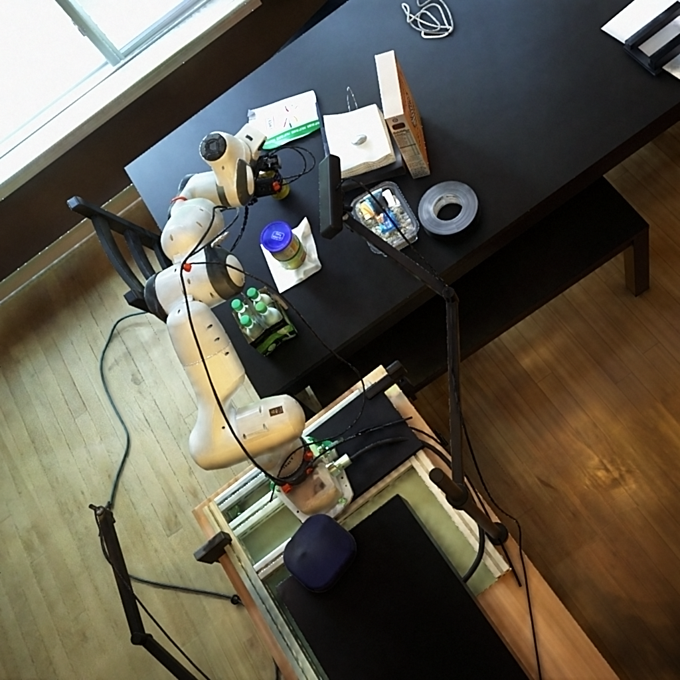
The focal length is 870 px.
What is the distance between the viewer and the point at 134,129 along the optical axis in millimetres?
3331

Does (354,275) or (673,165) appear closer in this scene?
(354,275)

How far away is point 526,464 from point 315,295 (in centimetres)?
91.9

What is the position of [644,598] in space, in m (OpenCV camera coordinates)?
(0.873, 0.742, 2.488)

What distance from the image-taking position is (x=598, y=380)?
274.8 cm

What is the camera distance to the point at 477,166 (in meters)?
2.307

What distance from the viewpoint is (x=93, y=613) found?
9.931 ft

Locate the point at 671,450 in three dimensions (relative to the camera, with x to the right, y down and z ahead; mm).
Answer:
(994, 332, 2606)

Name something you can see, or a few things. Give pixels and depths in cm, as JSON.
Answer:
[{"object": "black chair", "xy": [115, 224], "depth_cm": 244.3}, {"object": "dark blue case", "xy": [314, 544], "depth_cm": 194.2}, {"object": "orange cereal box", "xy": [404, 130], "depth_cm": 215.5}, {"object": "white rectangular sheet", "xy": [283, 275], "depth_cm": 237.9}]

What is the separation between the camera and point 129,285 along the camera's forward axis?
2248 millimetres

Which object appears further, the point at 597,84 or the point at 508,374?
the point at 508,374

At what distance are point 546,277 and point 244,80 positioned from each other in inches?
43.21

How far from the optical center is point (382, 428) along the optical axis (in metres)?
2.087

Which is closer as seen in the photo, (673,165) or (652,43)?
(652,43)

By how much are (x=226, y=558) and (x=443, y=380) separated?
1063 mm

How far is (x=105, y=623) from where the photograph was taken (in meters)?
2.999

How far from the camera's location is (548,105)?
230.3cm

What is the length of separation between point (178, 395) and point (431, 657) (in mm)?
1681
